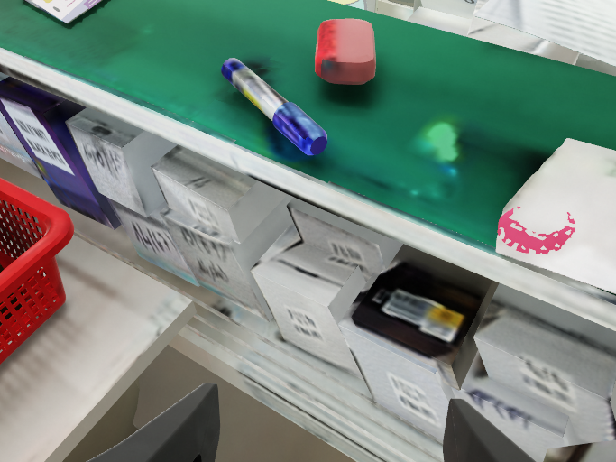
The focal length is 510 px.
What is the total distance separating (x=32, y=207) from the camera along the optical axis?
31.8cm

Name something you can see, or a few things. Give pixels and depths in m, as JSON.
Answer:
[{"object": "red basket", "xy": [14, 272], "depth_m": 0.283}, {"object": "marker", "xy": [259, 97], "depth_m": 0.263}]

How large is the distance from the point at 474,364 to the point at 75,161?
1.097 ft

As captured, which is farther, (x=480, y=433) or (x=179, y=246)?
(x=179, y=246)

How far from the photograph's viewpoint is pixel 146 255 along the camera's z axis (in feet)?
1.54

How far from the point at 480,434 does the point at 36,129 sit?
41.4 cm

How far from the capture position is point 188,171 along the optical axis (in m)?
0.36

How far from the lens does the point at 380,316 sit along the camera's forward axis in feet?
1.07

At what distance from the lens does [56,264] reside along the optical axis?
33.1cm

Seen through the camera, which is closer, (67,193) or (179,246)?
(179,246)

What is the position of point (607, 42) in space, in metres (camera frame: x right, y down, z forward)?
(0.186, -0.117, 0.315)

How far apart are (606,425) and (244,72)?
27.9cm

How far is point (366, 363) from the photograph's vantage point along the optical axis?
348 mm

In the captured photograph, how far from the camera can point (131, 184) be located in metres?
0.38

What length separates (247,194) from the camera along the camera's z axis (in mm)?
358

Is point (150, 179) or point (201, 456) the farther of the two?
point (150, 179)

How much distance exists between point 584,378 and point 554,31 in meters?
0.21

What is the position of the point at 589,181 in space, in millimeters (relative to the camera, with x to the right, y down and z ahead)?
(120, -21, 216)
